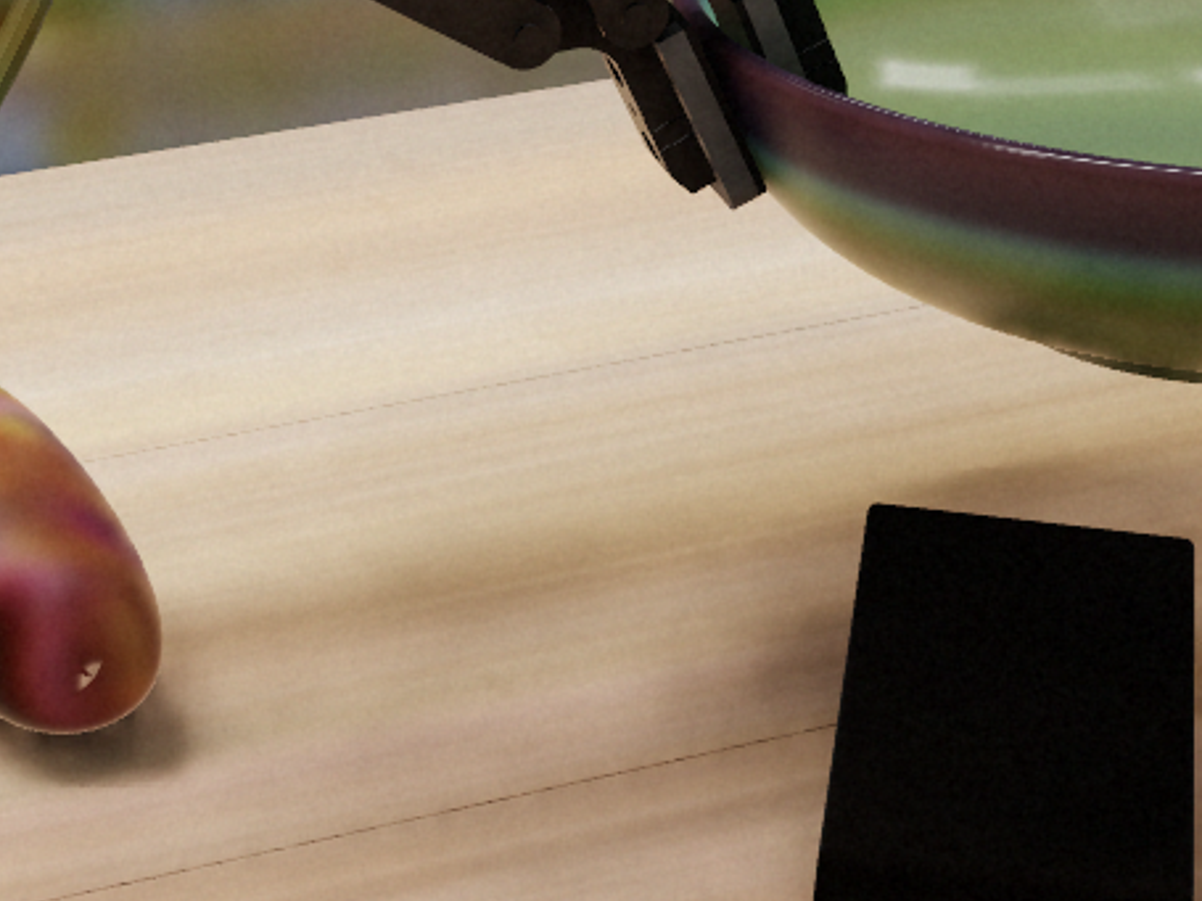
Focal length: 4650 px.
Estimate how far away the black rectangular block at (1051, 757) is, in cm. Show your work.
Real span ≈ 6.1 cm
Edge pixels: (835, 730), (1193, 775)
Span in the image = sqrt((1193 - 835)^2 + (775 - 730)^2) = 361 px
Distance = focal length * real span / span in the image = 4650 * 6.1 / 361 = 78.6 cm
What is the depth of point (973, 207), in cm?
75.4
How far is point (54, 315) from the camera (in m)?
1.018
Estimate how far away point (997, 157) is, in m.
0.744
